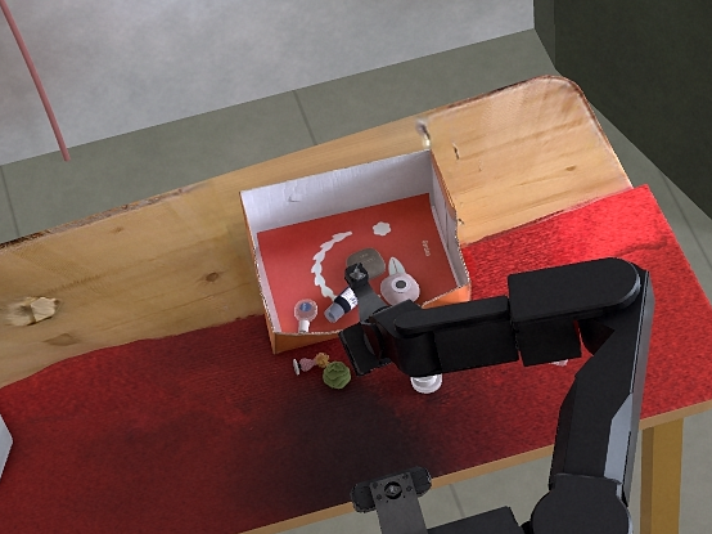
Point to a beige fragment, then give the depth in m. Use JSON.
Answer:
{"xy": [43, 312], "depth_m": 3.364}

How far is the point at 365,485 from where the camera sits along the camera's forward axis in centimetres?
271.5

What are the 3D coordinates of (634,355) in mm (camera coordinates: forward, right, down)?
(2877, 344, 110)

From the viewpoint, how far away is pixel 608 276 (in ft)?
9.65

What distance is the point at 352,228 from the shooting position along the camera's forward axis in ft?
11.19

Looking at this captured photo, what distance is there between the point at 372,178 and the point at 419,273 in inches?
6.09

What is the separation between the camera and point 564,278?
295.5 centimetres

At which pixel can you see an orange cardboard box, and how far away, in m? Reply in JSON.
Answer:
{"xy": [298, 201], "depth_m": 3.369}

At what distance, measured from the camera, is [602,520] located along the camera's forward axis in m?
2.72

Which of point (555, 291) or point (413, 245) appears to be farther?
point (413, 245)

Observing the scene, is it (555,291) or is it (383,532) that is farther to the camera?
(555,291)

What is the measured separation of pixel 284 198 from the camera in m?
3.36

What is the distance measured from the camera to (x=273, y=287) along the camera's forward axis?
11.010ft

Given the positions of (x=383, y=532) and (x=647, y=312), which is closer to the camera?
(x=383, y=532)

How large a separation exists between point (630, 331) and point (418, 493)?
0.37 meters

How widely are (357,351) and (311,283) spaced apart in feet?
0.81

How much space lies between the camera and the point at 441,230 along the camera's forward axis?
3.41 meters

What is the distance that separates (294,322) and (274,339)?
0.07 m

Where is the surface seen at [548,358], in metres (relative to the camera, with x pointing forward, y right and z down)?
(2.983, 0.246, 0.117)
